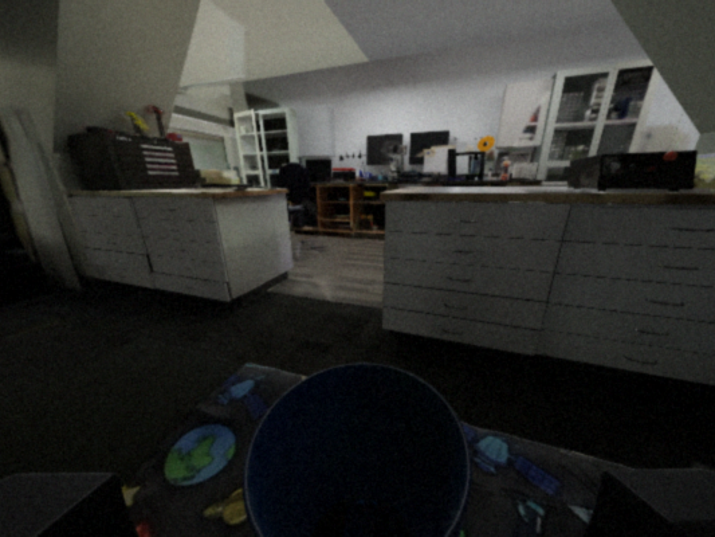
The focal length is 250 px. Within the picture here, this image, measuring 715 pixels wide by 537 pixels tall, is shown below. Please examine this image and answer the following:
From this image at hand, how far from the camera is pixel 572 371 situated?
4.135 feet

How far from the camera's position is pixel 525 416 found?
1.024 meters

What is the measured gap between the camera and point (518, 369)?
4.203 ft

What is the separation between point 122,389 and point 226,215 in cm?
174.9

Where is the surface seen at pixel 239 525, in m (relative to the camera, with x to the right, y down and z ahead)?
(-0.061, 0.134, 0.132)

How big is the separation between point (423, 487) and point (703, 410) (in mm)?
1772

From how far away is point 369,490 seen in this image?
138mm

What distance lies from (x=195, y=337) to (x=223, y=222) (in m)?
0.767

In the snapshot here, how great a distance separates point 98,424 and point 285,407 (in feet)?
0.637

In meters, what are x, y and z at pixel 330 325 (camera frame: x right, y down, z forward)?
(-0.179, 0.406, 1.731)

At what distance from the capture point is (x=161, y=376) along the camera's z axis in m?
0.243

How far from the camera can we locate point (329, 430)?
0.416 ft

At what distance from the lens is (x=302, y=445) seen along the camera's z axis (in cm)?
11.7

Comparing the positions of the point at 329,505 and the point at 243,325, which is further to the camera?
the point at 243,325

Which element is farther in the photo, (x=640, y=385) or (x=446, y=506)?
(x=640, y=385)

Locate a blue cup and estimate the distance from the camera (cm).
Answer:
[409,479], 12.2 cm

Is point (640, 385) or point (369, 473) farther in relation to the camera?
point (640, 385)

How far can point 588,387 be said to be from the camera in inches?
45.63
